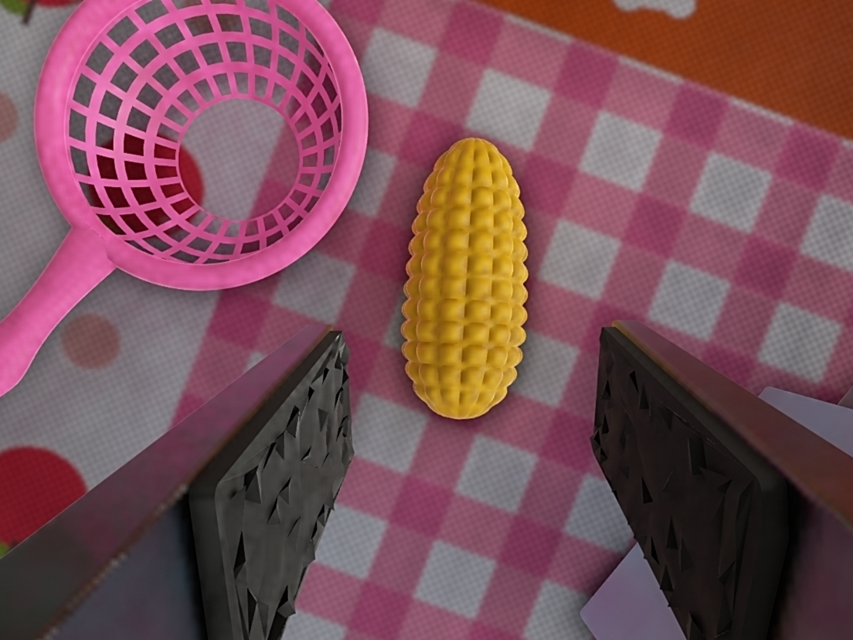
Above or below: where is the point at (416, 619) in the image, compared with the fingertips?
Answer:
Below
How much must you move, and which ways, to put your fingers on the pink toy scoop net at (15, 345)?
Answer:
9.6 centimetres to the left, 0.0 centimetres up and 2.7 centimetres forward
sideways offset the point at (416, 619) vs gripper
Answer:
1.3 centimetres to the left
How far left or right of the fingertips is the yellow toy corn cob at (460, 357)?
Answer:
0.2 centimetres to the left
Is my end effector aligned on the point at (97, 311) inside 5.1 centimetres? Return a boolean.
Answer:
False
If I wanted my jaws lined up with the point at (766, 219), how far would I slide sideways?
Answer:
7.5 centimetres to the right
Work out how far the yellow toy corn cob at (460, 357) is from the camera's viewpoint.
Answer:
12.3 centimetres
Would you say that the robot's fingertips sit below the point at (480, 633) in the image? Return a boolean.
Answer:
False
